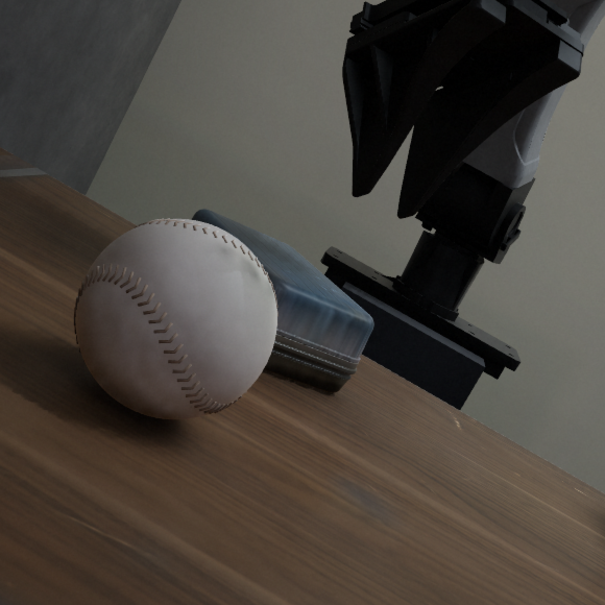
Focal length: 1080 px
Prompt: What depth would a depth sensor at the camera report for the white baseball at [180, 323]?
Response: about 36.6 centimetres

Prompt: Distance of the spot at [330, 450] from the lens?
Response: about 48.4 centimetres

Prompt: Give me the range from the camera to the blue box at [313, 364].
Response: about 55.4 centimetres

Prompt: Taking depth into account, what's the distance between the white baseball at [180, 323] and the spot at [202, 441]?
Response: about 6.5 centimetres

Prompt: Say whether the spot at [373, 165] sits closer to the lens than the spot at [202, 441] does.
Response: no

